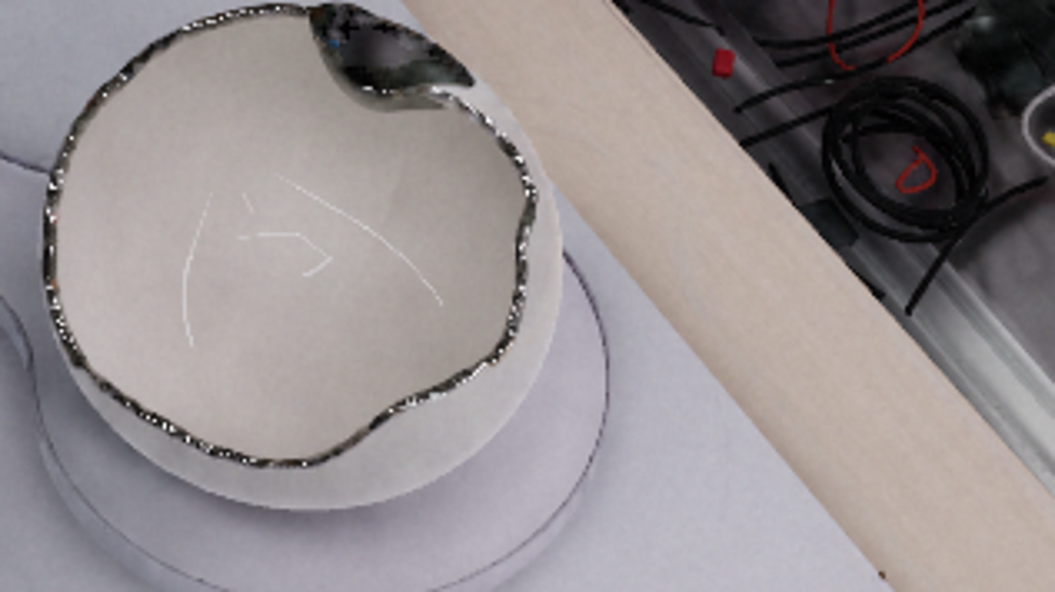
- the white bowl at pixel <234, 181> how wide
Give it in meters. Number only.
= 0.130
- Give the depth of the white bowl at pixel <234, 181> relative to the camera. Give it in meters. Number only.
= 0.530
